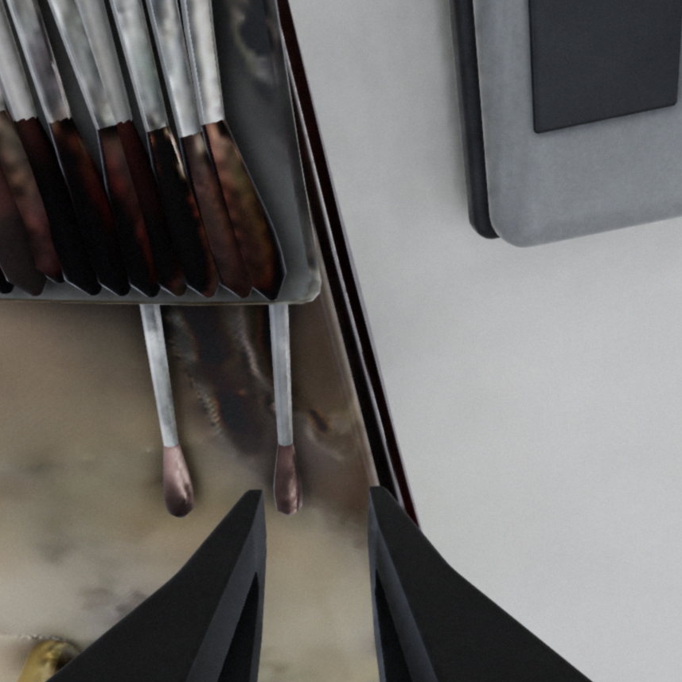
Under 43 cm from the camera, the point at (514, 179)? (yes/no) no
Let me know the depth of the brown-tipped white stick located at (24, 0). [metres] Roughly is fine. Somewhere near 0.07 m.
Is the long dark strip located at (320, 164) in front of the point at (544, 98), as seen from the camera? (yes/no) yes
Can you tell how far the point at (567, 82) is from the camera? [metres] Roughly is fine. The depth is 0.59 m.
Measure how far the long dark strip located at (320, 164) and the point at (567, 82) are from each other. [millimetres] Roughly 554 mm.
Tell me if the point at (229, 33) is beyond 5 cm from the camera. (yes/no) yes
